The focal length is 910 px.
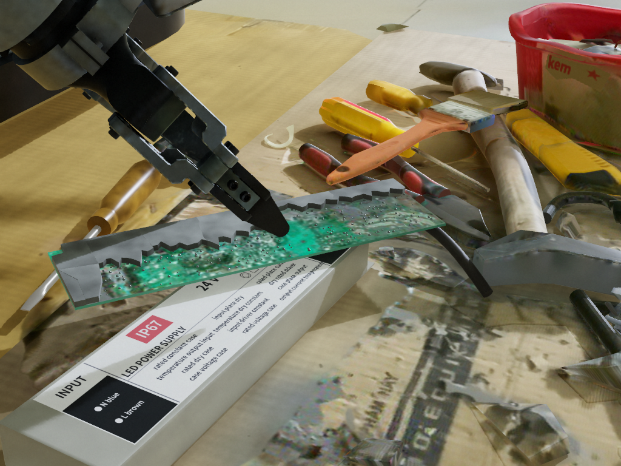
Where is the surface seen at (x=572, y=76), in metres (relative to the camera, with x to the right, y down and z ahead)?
(0.212, -0.126, 0.731)

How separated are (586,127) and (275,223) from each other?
376mm

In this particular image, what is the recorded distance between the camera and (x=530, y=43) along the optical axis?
74.9cm

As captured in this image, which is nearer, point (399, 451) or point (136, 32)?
point (399, 451)

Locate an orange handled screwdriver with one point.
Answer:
(129, 190)

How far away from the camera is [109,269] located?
0.49 meters

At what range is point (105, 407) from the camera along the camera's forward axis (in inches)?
15.94

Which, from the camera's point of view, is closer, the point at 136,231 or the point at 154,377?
the point at 154,377

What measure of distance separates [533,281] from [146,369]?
244 millimetres

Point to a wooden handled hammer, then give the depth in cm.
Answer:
[523,216], 58.3 cm

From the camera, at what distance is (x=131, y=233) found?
52.2 cm

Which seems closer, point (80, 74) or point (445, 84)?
point (80, 74)

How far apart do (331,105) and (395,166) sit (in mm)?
110

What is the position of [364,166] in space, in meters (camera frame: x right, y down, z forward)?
(0.039, -0.048, 0.658)

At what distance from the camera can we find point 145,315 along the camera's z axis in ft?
1.54

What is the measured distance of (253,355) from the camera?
1.493ft

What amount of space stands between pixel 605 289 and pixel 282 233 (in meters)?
0.21

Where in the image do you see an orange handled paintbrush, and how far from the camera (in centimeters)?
(465, 104), 73.3 centimeters

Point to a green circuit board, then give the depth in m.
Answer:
(304,239), 0.528 m

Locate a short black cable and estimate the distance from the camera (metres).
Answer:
(597, 196), 0.650 metres

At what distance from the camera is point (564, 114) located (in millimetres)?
754

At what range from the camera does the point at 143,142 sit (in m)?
0.42
